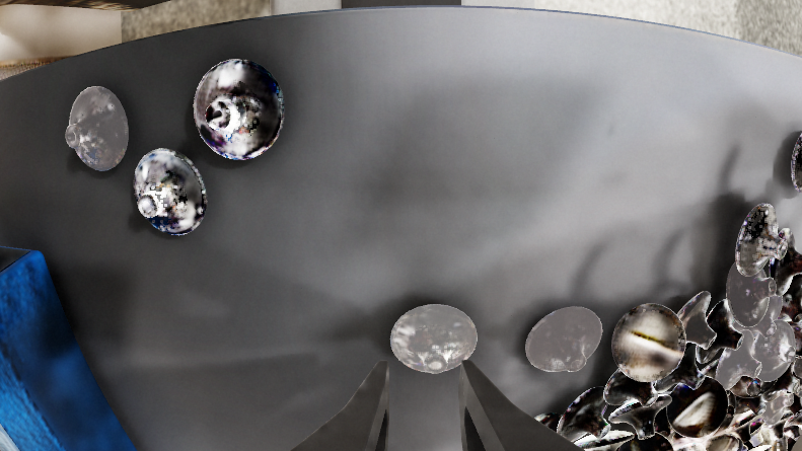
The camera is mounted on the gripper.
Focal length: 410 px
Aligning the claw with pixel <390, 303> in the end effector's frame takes 1.1 cm left and 1.1 cm up.
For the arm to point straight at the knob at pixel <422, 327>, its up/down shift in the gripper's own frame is 0.7 cm up.
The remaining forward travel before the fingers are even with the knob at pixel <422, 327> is 1.5 cm.
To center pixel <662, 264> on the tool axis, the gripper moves 9.1 cm right and 2.3 cm up.
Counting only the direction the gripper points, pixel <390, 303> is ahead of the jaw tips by 2.4 cm.
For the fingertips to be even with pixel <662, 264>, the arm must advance 2.3 cm.
